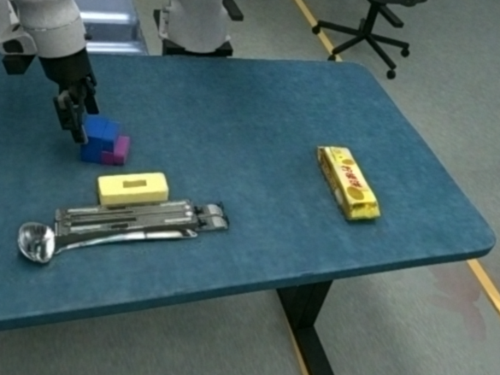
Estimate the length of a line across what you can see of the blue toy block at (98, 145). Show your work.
Actual size ≈ 8.6 cm
Edge pixels: (96, 163), (103, 117)
Size in pixels = √((103 - 96)² + (163 - 117)²) = 47 px
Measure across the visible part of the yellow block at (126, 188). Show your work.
Actual size ≈ 11.4 cm
Edge pixels: (98, 190), (167, 186)
Size in pixels = √((167 - 98)² + (190 - 186)²) = 69 px
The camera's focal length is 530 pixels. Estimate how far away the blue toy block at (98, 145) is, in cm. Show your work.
Depth = focal length × actual size / size in pixels = 530 × 8.6 / 47 = 97.0 cm
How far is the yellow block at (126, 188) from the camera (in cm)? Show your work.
Depth = focal length × actual size / size in pixels = 530 × 11.4 / 69 = 87.6 cm
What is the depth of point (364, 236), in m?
1.007
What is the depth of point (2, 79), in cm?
110.1
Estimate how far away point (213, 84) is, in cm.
126.8
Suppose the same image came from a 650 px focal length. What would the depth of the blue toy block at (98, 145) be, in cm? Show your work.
Depth = focal length × actual size / size in pixels = 650 × 8.6 / 47 = 118.9 cm
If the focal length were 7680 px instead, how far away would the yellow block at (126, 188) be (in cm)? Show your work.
Depth = focal length × actual size / size in pixels = 7680 × 11.4 / 69 = 1268.9 cm
